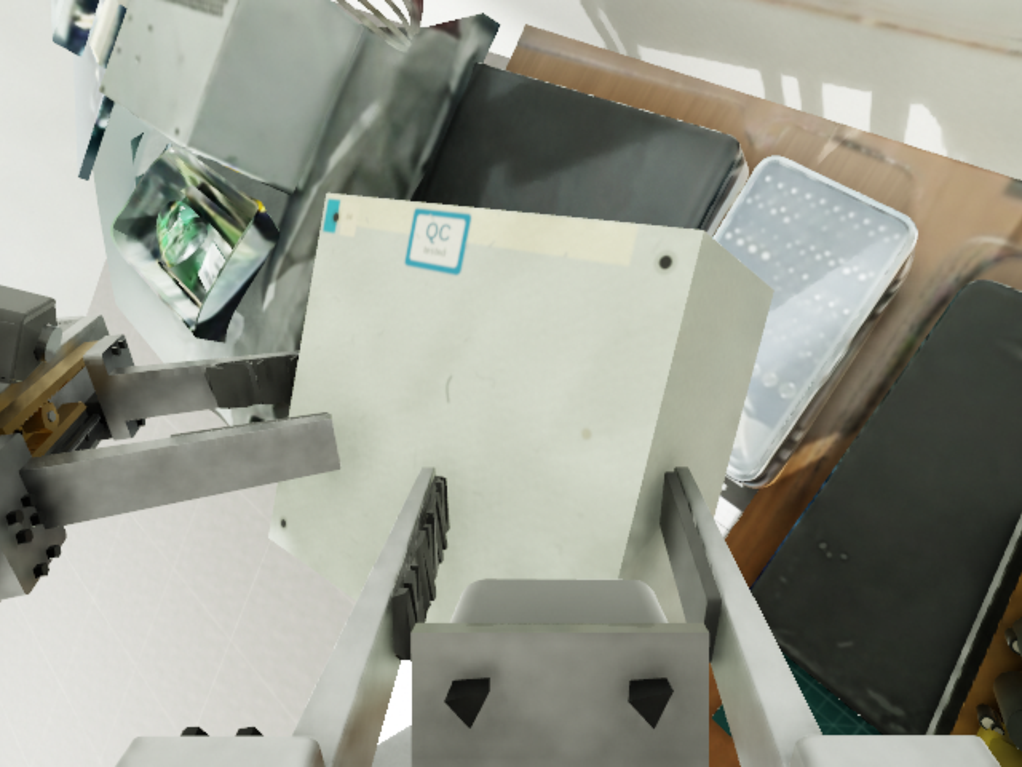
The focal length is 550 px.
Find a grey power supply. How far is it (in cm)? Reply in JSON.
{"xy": [230, 61], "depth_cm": 35.8}
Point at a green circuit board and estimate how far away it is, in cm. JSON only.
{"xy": [182, 227], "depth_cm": 49.9}
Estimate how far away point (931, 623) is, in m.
0.28
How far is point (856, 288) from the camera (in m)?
0.29
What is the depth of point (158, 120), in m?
0.38
